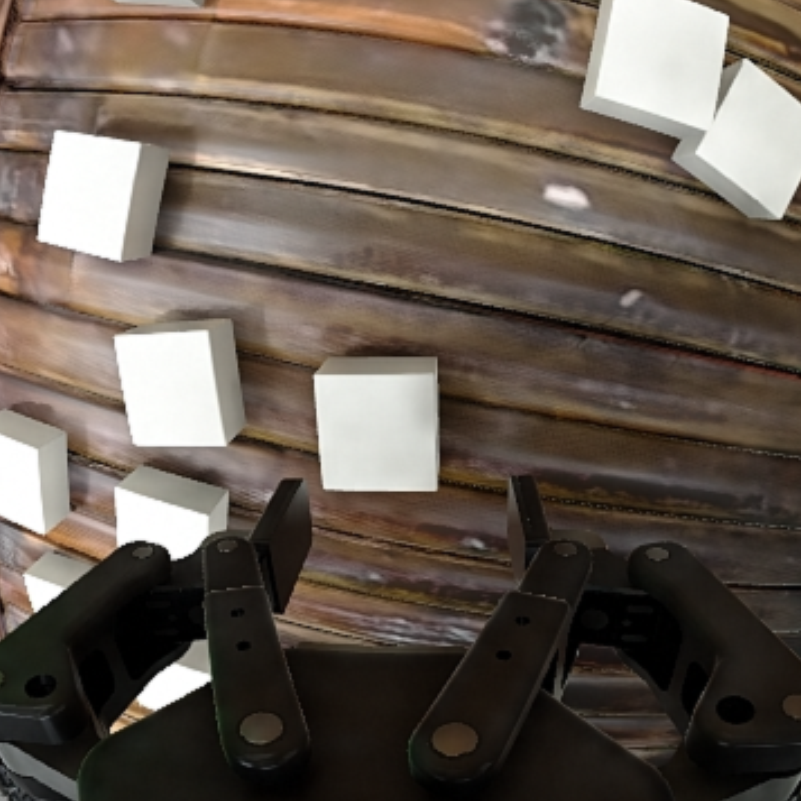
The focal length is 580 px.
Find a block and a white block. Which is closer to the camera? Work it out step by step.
Block: pixel (389, 447), depth ≈ 21.2 cm
White block: pixel (737, 164), depth ≈ 18.7 cm
Compare the depths: 18.7 < 21.2
Closer: white block
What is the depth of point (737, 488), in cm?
23.9
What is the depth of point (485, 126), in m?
0.21
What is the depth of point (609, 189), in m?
0.22
